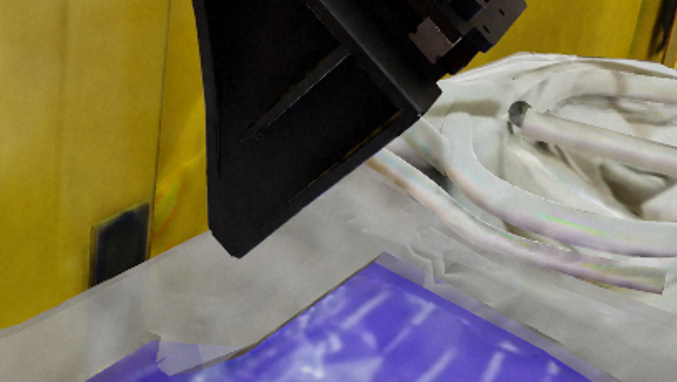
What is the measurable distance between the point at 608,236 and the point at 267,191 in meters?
0.211

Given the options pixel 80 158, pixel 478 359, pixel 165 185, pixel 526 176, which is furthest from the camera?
pixel 165 185

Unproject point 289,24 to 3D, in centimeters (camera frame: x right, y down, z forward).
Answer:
(-1.2, -4.1, 30.7)

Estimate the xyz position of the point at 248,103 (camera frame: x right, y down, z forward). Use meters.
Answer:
(-0.023, -0.022, 0.319)

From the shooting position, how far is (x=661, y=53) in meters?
1.208

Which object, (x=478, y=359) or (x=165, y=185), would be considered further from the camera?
(x=165, y=185)

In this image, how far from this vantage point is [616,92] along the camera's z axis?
635mm

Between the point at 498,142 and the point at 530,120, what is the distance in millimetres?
20

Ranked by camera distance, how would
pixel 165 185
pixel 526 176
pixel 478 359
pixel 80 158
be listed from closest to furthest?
pixel 478 359 < pixel 80 158 < pixel 526 176 < pixel 165 185

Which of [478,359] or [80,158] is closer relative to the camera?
[478,359]

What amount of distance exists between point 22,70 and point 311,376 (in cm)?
16.4

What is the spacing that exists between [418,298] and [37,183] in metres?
0.165

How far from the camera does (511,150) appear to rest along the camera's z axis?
1.885 ft

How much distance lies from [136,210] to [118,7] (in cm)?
9.9

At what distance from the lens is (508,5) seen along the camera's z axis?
0.324 meters

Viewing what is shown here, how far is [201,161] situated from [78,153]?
0.397ft

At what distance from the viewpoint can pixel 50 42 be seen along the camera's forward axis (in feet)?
1.620

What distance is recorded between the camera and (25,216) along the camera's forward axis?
51.5 centimetres

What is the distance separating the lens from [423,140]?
552 millimetres

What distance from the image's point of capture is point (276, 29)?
1.013 ft

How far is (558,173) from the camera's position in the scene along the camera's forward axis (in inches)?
22.88

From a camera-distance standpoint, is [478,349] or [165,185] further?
[165,185]

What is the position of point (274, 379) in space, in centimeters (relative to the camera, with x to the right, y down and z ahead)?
(-2.4, 7.2, 46.9)
